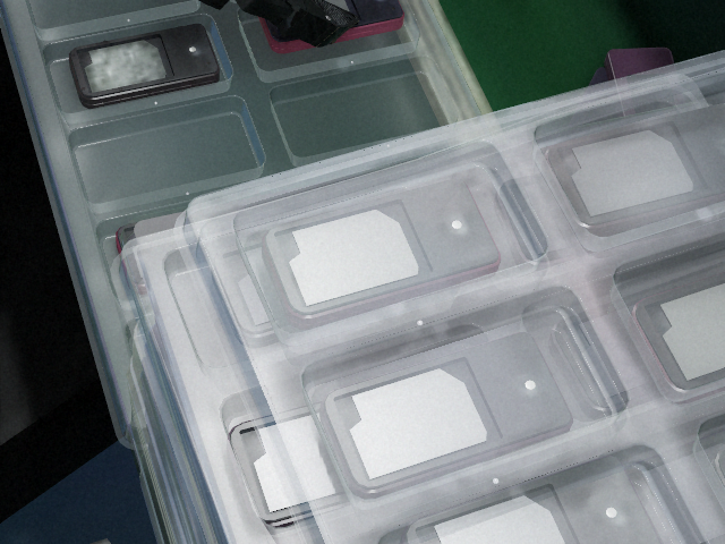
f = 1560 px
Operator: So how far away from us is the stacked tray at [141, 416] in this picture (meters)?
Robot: Estimated at 0.90 m.
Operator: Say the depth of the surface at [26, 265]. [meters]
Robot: Roughly 1.64 m from the viewpoint.
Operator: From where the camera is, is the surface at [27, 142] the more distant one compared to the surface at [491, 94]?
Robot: Yes.
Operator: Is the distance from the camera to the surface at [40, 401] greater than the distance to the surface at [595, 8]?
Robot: Yes.
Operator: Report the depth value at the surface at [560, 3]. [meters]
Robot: Around 1.33 m.
